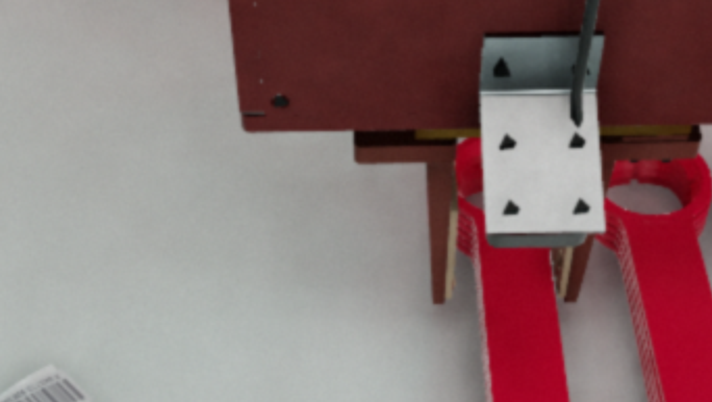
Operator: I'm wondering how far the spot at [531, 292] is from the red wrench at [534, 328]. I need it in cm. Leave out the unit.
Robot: 1.3
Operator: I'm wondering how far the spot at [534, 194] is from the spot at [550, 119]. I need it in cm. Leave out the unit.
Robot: 1.9
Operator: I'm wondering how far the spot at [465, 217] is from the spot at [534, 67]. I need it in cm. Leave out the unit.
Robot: 10.8
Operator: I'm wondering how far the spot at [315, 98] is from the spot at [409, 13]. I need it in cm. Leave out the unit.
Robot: 3.4
